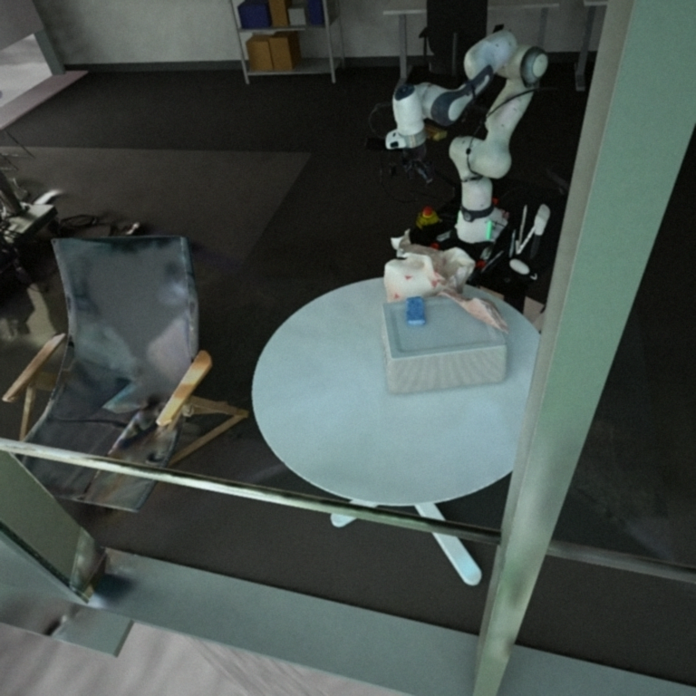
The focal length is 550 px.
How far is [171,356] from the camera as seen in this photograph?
93.67 inches

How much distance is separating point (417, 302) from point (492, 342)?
0.943 ft

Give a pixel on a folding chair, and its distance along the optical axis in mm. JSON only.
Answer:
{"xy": [141, 385], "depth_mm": 2417}

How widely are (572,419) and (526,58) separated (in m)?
1.566

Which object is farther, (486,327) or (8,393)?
(8,393)

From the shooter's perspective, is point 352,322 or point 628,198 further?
point 352,322

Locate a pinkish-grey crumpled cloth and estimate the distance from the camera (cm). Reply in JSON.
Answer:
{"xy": [489, 312], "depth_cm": 164.8}

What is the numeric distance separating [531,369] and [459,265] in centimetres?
46.6

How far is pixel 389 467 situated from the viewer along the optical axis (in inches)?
62.34

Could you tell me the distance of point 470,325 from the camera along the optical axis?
1.735m

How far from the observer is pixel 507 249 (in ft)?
7.233

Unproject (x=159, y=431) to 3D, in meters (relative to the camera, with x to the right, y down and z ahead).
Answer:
(-0.793, 0.352, 2.302)

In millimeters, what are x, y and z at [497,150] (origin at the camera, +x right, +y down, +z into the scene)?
(525, -694, 1933)

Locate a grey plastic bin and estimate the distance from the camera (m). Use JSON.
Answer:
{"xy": [471, 352], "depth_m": 1.663}

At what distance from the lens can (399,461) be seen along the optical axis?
5.225 ft

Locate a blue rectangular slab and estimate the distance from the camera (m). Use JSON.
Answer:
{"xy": [413, 308], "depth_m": 1.794}

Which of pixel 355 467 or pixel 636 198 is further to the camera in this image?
pixel 355 467

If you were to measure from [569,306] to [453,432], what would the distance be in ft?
3.661

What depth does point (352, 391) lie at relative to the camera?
1.801 m

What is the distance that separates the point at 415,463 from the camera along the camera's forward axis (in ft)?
5.193

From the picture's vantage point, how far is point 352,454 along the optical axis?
1.627m
